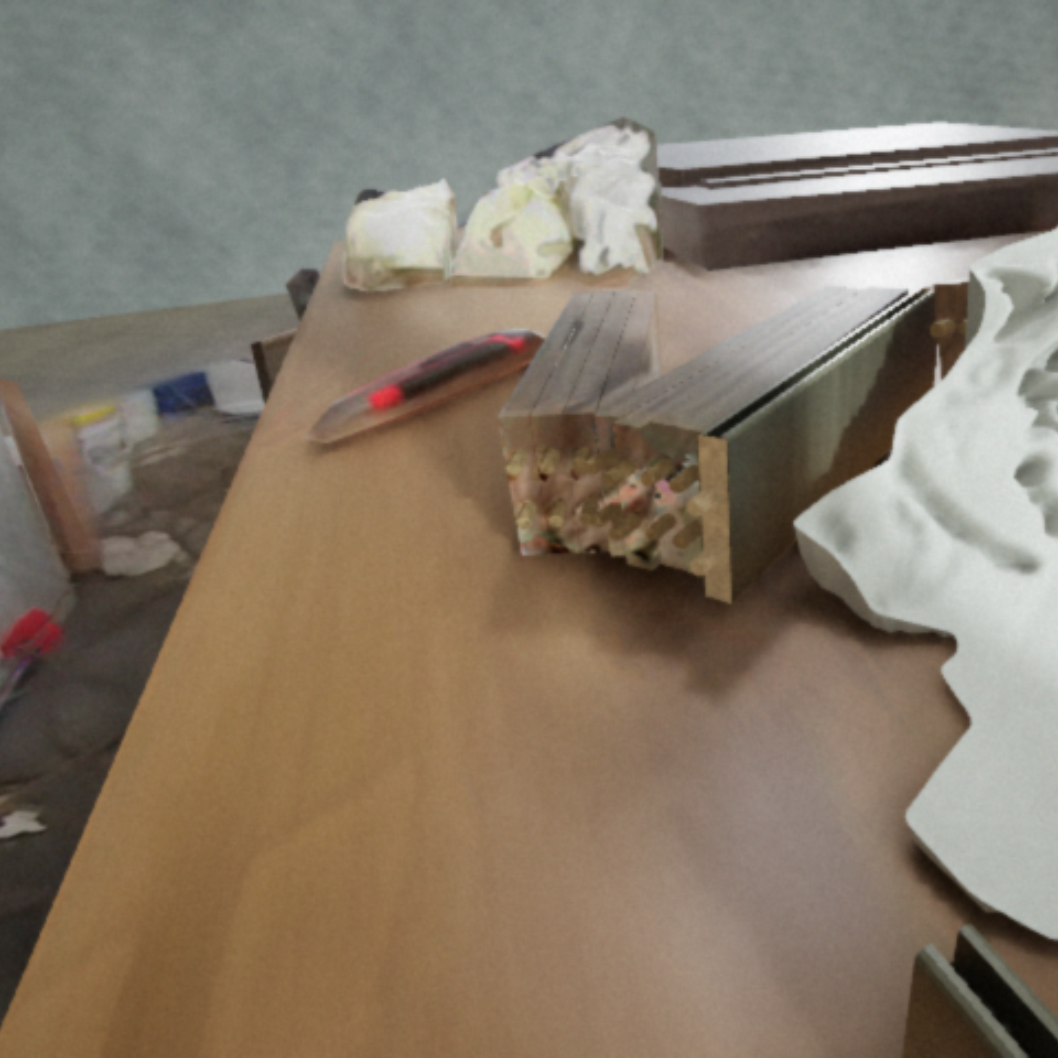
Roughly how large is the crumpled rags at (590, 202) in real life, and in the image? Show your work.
True size ≈ 17.9 cm
Endpoints: (476, 202), (660, 202)
Size in pixels = 660 − 476 = 184 px
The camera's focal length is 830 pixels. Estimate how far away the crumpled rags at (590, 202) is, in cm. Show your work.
Distance from the camera = focal length × true size / size in pixels = 830 × 17.9 / 184 = 80.7 cm
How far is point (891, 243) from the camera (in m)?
0.787
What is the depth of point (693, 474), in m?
0.278
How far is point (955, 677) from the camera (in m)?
0.242
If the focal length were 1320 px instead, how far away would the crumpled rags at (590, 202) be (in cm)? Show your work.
Distance from the camera = focal length × true size / size in pixels = 1320 × 17.9 / 184 = 128.4 cm
